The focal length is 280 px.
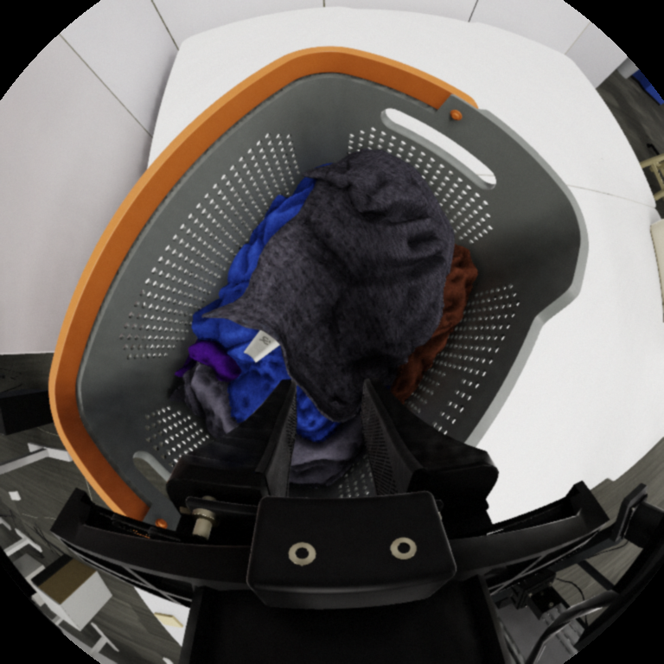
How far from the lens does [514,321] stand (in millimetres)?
172

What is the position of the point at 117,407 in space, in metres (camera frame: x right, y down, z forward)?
(-0.190, 0.067, 0.189)

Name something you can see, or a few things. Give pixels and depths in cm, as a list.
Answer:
- dark gray towel (351,258): 24.1 cm
- gray perforated plastic basket (533,210): 16.3 cm
- purple cloth (217,359): 27.4 cm

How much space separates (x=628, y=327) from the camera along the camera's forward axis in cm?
31.6

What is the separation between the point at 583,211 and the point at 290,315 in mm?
535

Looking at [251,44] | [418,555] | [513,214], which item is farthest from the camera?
[251,44]

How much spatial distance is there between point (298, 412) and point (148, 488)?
0.16m

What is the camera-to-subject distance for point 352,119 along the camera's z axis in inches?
7.98

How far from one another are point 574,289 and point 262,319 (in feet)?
0.80

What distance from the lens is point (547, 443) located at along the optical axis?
0.31 m

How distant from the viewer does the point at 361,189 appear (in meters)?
0.22

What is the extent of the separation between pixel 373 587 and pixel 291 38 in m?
0.71

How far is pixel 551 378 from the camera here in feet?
1.04

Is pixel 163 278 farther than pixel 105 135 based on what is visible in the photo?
No

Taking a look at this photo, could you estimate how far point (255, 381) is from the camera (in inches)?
11.10

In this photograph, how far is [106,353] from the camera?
0.17m

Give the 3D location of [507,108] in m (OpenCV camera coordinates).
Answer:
(0.332, -0.422, 0.330)

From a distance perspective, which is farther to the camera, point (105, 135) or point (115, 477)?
point (105, 135)
